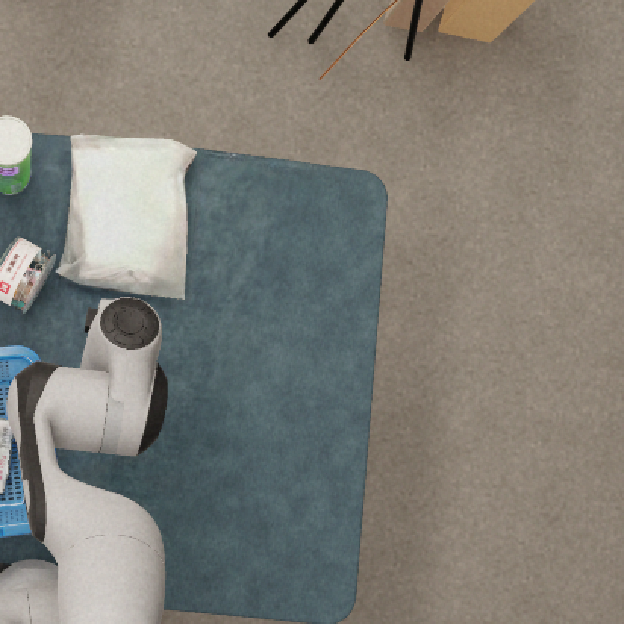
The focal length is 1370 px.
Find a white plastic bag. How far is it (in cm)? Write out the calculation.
Position in the image: (123, 255)
Endpoints: (119, 292), (137, 137)
Size in pixels = sqrt((137 - 119)**2 + (292 - 137)**2) = 156 px
Real size ~ 23.5 cm
Distance from the camera = focal length * real size / size in pixels = 1370 * 23.5 / 156 = 206.4 cm
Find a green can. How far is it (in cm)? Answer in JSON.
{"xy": [3, 176], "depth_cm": 195.9}
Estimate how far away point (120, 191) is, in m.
2.046
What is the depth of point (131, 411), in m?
1.571
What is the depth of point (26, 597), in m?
1.638
